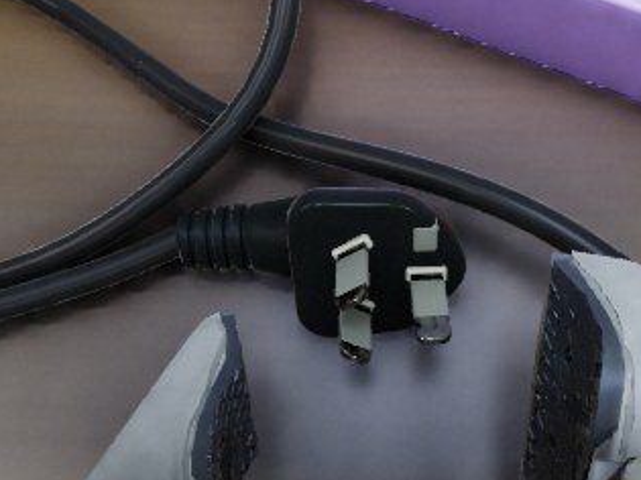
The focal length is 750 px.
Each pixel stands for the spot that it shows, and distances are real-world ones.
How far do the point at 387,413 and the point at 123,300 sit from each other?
0.064 m

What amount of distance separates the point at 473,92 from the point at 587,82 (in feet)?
0.086

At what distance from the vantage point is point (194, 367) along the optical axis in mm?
111

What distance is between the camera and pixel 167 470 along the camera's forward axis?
0.097m

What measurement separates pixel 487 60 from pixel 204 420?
116mm

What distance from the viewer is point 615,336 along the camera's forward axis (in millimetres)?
85

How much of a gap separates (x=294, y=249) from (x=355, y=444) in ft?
0.145

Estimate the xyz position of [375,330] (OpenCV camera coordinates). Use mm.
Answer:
(12, 19, 156)

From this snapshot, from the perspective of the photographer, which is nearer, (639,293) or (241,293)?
(639,293)

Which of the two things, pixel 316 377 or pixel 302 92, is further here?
pixel 302 92

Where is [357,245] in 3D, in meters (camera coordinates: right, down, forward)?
(0.007, 0.001, 0.142)

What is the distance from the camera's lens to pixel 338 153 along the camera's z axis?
0.154 m

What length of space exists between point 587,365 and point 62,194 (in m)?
0.131

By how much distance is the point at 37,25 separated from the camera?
0.194 meters

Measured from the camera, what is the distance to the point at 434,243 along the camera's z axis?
0.142m

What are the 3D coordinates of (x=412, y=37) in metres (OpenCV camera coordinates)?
(0.022, -0.049, 0.183)

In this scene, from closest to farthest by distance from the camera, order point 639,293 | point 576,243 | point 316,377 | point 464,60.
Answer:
1. point 639,293
2. point 576,243
3. point 316,377
4. point 464,60

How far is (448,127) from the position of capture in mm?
175

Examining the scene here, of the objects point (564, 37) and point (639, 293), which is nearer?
point (639, 293)

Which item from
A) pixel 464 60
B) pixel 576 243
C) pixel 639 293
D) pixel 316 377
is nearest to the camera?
pixel 639 293

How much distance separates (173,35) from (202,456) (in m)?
0.122

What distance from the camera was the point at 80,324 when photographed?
0.169 metres

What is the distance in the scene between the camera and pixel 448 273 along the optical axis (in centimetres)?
14.6
